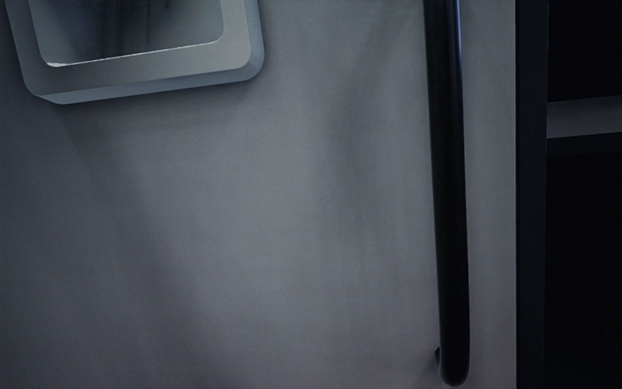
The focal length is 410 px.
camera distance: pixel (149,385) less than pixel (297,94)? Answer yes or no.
No.
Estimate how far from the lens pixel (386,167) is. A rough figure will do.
18 cm.
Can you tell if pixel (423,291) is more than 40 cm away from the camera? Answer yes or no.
No.
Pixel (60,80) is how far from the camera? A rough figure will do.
18 cm.
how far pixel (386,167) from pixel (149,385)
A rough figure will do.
18 cm.
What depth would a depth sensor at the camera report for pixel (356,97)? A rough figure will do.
18 cm.
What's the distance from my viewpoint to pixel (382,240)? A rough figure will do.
19 cm.
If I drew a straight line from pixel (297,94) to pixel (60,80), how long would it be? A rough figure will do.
11 cm.
